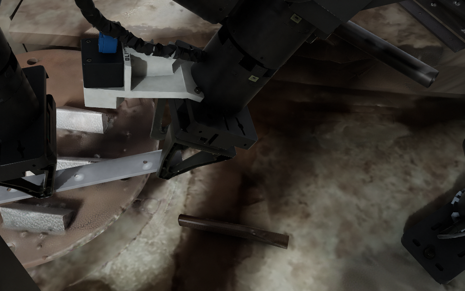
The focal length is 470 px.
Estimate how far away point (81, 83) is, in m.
0.636
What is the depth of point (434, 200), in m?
0.609
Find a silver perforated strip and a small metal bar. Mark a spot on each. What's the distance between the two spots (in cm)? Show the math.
Silver perforated strip: pixel (103, 172), depth ≈ 44.9 cm
Small metal bar: pixel (252, 233), depth ≈ 56.9 cm
Offset across the image ≈ 16.6 cm
Depth offset = 56.9 - 44.9 = 12.0 cm
Distance = sqrt(offset across the image^2 + depth offset^2) = sqrt(16.6^2 + 12.0^2) = 20.5 cm
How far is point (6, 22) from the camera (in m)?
0.697
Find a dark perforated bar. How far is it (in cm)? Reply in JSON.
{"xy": [430, 20], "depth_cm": 65.9}
